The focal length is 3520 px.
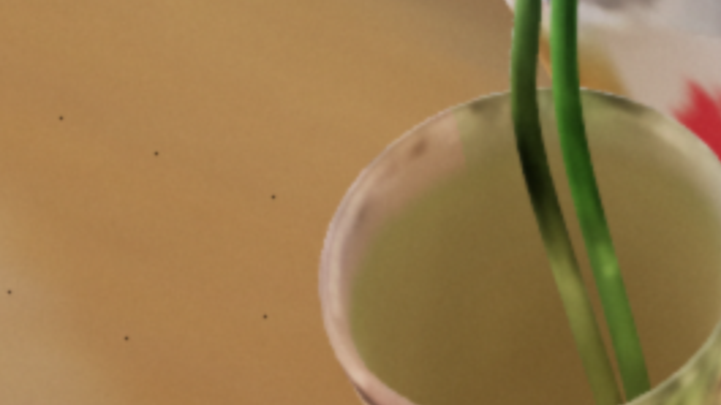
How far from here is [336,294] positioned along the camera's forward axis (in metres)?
0.53

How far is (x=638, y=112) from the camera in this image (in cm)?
54.3

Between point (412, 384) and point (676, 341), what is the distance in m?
0.04

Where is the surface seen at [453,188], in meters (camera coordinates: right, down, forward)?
(0.015, -0.002, 0.555)

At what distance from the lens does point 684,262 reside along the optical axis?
0.56 meters

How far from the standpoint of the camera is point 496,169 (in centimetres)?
55.6

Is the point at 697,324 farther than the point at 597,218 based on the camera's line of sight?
Yes

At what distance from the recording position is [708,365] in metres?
0.52

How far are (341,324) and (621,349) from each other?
0.139ft

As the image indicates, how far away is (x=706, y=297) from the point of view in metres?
0.56

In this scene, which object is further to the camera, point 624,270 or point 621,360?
point 624,270

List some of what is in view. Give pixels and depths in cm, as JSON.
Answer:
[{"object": "green sticks", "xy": [602, 392], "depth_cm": 52.6}]

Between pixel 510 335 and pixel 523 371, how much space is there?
0.40 inches

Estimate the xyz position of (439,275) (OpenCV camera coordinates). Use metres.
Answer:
(0.013, 0.012, 0.565)

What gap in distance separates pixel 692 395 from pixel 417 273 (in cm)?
5.9

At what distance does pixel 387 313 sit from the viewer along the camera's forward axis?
0.56 m

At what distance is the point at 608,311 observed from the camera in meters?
0.53

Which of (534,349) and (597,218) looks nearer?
(597,218)
